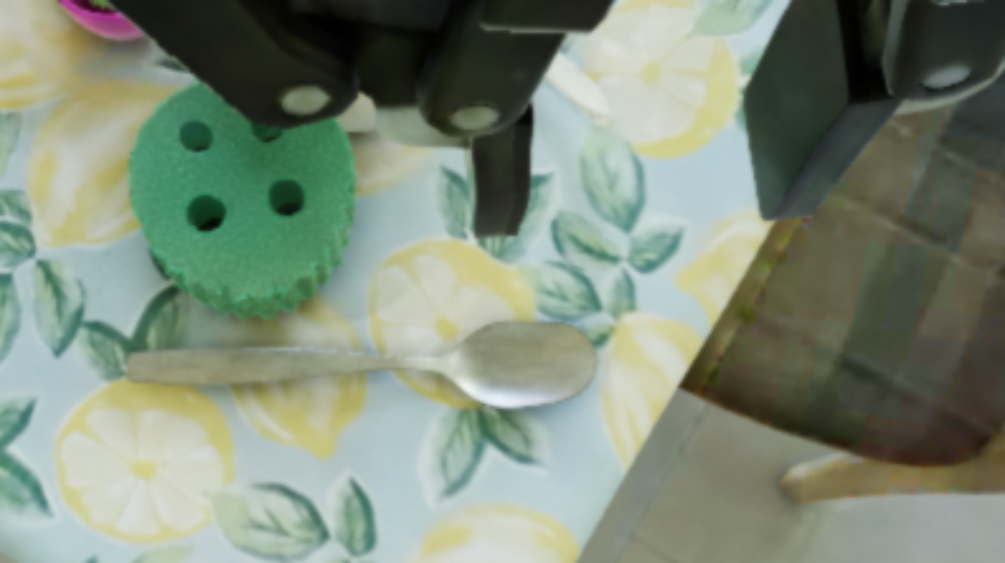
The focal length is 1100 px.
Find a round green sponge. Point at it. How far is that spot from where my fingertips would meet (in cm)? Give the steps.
Where the fingertips would meet: pixel (629, 174), depth ~ 16.6 cm
Round green sponge: pixel (178, 191), depth ~ 46.2 cm
Forward = object depth - fingertip depth = 46.2 - 16.6 = 29.6 cm
Right of the fingertips ~ -12.0 cm
Down from the fingertips ~ -5.2 cm
Distance = sqrt(forward**2 + right**2 + down**2) = sqrt(29.6**2 + (-12.0)**2 + (-5.2)**2) = 32.4 cm
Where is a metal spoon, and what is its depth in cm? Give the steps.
Position in the image: (488, 379)
Edges: (127, 365), (595, 365)
Span in pixels = 595 - 127 = 468 px
Real span ~ 20.5 cm
Depth = focal length * real span / span in pixels = 1100 * 20.5 / 468 = 48.2 cm
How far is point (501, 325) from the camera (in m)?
0.487
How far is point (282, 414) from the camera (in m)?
0.489
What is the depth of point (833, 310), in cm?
80.8
